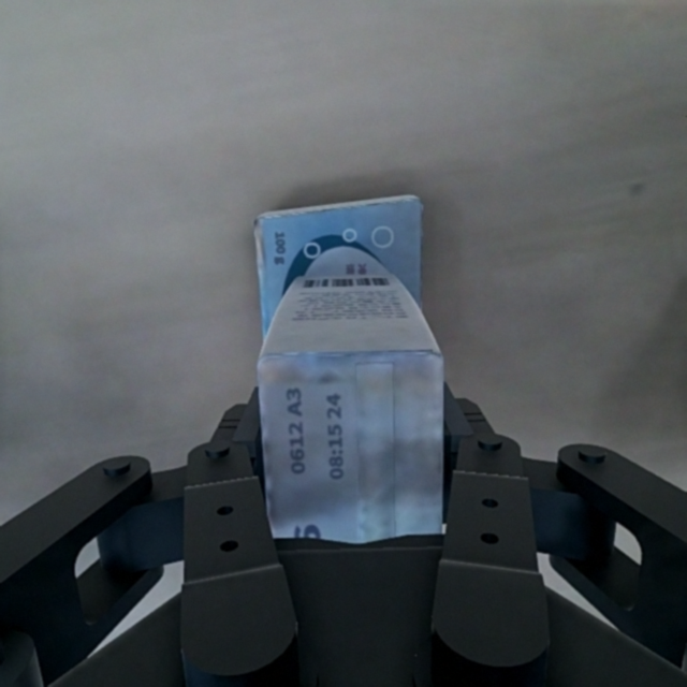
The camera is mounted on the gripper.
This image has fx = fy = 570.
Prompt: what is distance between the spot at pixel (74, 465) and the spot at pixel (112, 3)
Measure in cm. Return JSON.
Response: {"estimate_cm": 20.0}

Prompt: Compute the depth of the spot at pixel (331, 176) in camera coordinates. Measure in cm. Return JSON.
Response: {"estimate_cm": 23.6}

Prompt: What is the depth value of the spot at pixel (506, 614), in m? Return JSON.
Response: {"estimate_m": 0.061}

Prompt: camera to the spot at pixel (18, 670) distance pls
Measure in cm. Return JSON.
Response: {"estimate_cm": 7.4}

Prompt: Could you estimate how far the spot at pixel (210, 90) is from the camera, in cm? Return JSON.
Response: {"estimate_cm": 22.6}

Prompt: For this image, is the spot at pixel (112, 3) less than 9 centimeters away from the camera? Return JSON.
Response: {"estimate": false}

